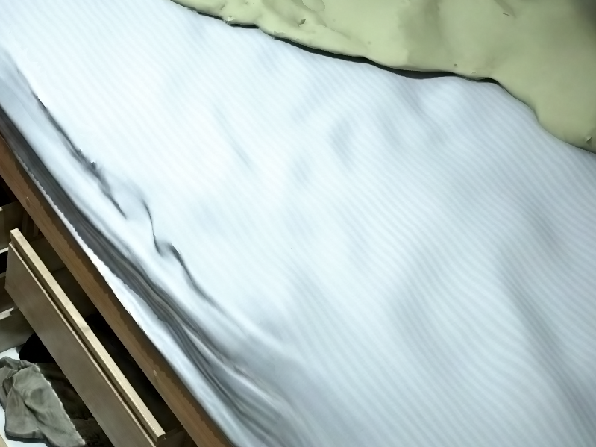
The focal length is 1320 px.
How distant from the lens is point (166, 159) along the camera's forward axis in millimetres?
2567

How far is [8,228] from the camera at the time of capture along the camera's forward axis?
3078mm

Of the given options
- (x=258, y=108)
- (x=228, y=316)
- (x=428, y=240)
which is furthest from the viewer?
(x=258, y=108)

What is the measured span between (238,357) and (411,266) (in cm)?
38.5

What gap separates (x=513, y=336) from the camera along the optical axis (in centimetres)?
240.7

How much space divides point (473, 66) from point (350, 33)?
28.1 centimetres

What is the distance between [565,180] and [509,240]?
10.36 inches

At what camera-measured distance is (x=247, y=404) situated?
2.36 meters

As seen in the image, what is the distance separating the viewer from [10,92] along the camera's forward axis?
8.940 feet

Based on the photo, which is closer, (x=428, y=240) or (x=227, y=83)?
(x=428, y=240)

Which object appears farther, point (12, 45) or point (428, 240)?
point (12, 45)

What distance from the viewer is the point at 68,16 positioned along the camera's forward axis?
277.8 centimetres

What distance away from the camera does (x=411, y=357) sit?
235.0 centimetres

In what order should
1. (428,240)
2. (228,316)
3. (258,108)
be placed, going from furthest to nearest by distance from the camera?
(258,108), (428,240), (228,316)

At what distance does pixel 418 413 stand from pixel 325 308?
259 mm

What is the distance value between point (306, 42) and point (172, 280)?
0.69 meters

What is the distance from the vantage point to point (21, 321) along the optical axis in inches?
124.81

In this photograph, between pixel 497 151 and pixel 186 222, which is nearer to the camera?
pixel 186 222

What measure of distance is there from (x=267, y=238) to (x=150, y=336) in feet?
0.99

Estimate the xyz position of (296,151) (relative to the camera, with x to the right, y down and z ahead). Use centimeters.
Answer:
(-0.3, -14.5, 264.5)

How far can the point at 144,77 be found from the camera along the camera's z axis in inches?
106.06

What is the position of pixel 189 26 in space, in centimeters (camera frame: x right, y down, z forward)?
(-23.3, -42.2, 284.1)

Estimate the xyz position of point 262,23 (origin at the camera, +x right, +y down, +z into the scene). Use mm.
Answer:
(-77, -433, 2866)
